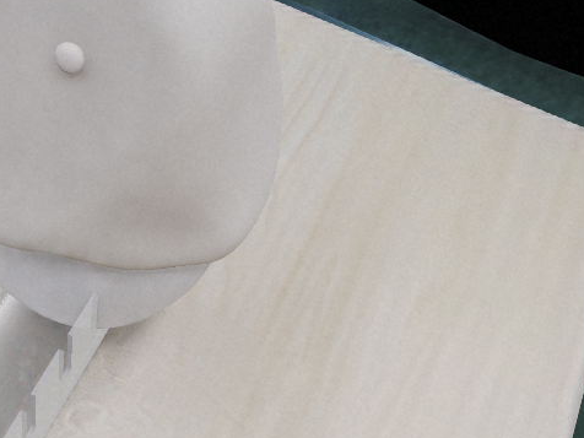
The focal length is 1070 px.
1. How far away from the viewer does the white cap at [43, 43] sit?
48.1 centimeters.
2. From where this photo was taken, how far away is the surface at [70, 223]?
52.6 centimeters.
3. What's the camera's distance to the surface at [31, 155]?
51.3 centimeters.
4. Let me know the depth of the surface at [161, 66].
46.9 centimeters.
